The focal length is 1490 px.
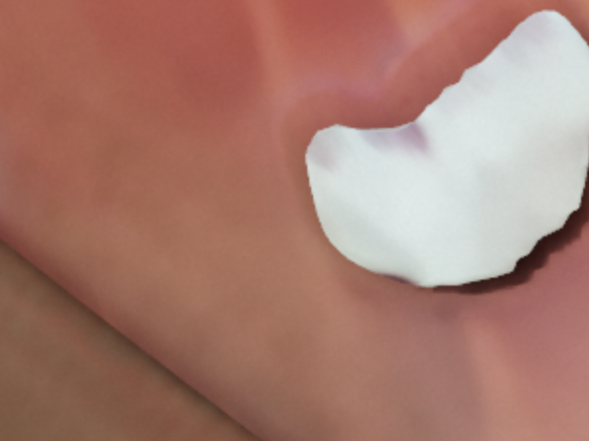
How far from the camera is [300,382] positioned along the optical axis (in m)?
0.380

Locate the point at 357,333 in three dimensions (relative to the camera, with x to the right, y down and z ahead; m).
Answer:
(0.016, 0.029, 0.376)

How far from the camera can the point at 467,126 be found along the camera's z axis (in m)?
0.362

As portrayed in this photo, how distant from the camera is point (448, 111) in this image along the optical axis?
36.7cm

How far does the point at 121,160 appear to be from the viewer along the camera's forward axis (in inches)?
16.61

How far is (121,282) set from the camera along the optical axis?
412 millimetres

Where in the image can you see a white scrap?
[507, 176]

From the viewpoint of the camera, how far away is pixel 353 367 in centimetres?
37.4

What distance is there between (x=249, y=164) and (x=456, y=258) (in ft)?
0.242

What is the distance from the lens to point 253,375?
0.386 m

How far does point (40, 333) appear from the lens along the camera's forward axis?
34.6 cm

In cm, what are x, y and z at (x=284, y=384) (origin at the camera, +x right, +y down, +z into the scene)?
(-0.2, 4.2, 38.2)
